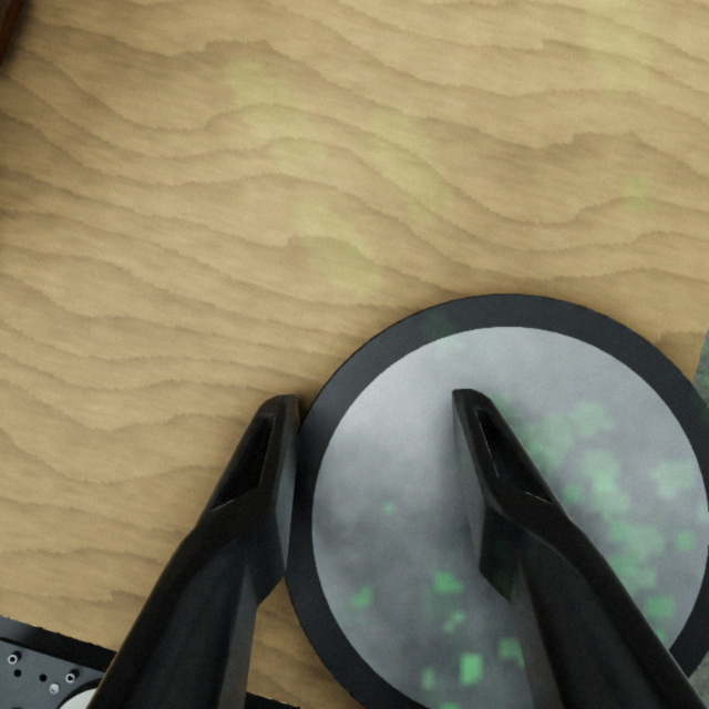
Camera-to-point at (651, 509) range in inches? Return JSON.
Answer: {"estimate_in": 3.6}
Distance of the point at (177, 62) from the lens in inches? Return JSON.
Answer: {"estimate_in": 4.0}
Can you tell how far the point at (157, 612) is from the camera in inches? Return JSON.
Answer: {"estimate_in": 2.3}
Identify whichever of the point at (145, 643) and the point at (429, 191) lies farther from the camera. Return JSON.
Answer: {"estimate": "point at (429, 191)"}
